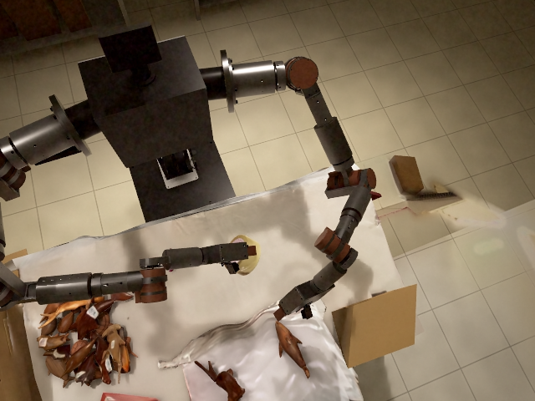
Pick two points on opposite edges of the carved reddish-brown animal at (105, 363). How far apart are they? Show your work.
Actual size ≈ 16.3 cm
Edge pixels: (97, 333), (110, 383)
Apparent size = √((110 − 97)² + (383 − 333)²) = 52 px
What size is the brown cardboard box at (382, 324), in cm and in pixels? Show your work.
Actual size ≈ 24.0 cm
Edge pixels: (338, 340), (415, 313)
Apparent size = √((415 − 338)² + (340 − 313)²) = 82 px
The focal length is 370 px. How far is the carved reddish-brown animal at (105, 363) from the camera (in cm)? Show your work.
Depth = focal length × actual size / apparent size = 370 × 16.3 / 52 = 116.0 cm
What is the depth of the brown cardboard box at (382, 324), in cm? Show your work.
Depth = focal length × actual size / apparent size = 370 × 24.0 / 82 = 108.3 cm
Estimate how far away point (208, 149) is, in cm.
202.1
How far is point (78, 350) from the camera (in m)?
1.20
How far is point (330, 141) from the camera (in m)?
1.09
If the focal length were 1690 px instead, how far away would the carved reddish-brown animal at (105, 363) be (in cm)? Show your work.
Depth = focal length × actual size / apparent size = 1690 × 16.3 / 52 = 529.8 cm
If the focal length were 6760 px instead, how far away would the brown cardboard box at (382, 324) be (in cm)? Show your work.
Depth = focal length × actual size / apparent size = 6760 × 24.0 / 82 = 1978.5 cm
